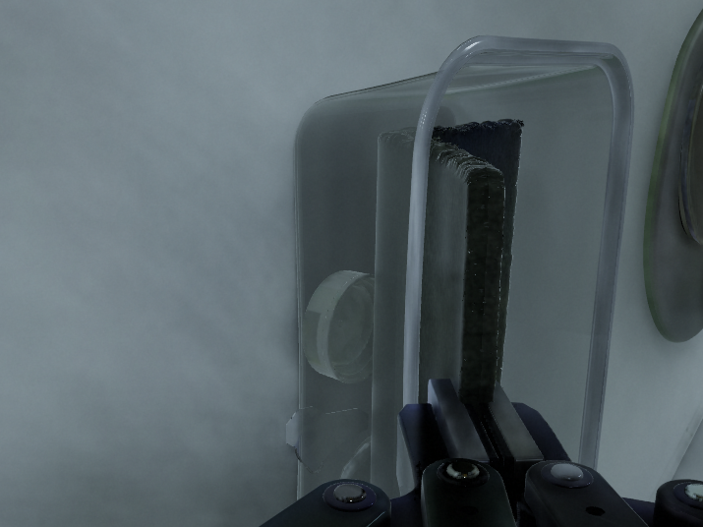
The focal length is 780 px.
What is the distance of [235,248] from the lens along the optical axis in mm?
199

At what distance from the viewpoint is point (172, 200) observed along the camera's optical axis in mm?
181

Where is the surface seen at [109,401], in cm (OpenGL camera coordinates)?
(-5.5, -3.2, -17.6)

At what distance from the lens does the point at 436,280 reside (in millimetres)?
172

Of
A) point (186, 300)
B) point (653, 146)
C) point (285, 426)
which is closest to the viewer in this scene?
point (186, 300)

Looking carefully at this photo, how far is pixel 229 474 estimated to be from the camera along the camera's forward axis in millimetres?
211

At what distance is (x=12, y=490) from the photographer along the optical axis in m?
0.160

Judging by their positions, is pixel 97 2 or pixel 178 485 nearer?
pixel 97 2

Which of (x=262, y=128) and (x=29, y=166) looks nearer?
(x=29, y=166)

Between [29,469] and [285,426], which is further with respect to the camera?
[285,426]

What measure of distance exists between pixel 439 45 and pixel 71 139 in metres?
0.137

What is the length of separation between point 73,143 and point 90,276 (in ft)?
0.095

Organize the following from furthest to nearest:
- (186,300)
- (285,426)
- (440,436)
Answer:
(285,426), (186,300), (440,436)

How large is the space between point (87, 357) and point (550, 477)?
0.334 ft

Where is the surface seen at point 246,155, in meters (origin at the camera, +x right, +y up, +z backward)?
(-0.027, 0.027, -0.197)

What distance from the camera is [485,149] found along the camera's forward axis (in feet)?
0.796

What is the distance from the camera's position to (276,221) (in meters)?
0.210

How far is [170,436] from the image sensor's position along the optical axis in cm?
19.2

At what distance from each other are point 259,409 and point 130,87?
9.5cm

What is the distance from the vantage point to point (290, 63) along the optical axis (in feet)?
0.670

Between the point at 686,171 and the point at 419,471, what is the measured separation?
37.1 centimetres

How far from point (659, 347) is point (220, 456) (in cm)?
36.0

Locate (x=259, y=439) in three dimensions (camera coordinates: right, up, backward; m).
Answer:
(-0.026, -0.049, -0.218)
